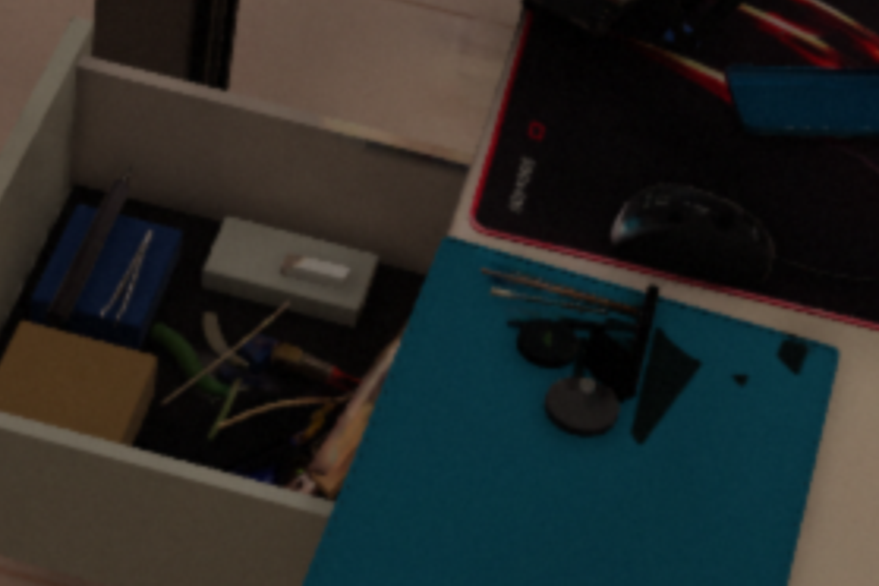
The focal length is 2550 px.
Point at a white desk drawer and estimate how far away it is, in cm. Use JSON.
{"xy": [178, 143], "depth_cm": 207.1}
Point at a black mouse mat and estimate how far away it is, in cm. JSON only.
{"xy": [578, 181], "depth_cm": 194.0}
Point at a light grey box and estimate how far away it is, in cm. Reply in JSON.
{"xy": [231, 272], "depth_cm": 203.8}
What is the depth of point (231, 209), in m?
2.106
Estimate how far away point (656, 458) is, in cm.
175.0
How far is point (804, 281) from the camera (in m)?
1.889
